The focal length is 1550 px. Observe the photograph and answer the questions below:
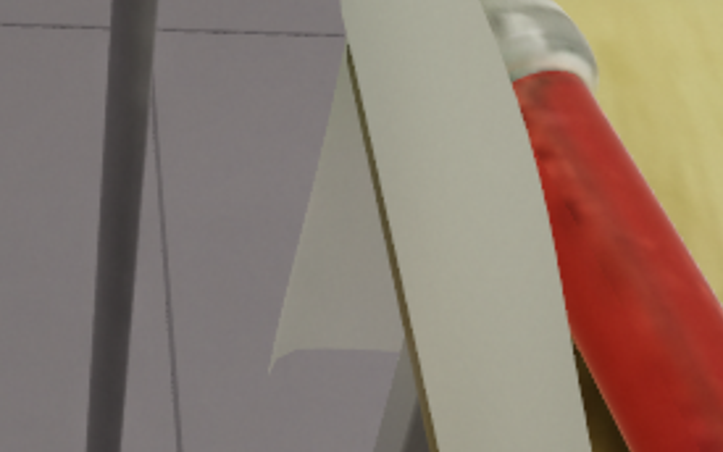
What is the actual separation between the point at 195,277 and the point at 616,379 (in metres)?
1.081

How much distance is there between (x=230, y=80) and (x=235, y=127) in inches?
3.04

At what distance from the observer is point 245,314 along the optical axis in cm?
144.4

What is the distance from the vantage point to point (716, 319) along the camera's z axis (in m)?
0.410

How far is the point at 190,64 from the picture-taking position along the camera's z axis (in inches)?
66.45

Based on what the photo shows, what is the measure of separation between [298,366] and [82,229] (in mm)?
257

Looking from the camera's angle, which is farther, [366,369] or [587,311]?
[366,369]

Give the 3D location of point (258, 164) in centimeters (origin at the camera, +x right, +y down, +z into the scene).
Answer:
(-10.6, -6.4, 159.2)

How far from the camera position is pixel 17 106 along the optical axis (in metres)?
1.596

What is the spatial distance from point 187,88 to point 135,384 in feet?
1.357

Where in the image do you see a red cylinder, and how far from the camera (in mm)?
(629,256), 421 mm

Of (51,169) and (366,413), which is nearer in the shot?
(366,413)

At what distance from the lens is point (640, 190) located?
441 mm

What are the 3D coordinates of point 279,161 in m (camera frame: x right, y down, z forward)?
(-0.085, -0.067, 1.600)

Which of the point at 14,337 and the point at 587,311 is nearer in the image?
the point at 587,311

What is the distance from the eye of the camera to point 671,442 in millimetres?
390

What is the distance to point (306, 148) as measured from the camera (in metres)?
1.621

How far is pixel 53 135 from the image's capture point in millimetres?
1574
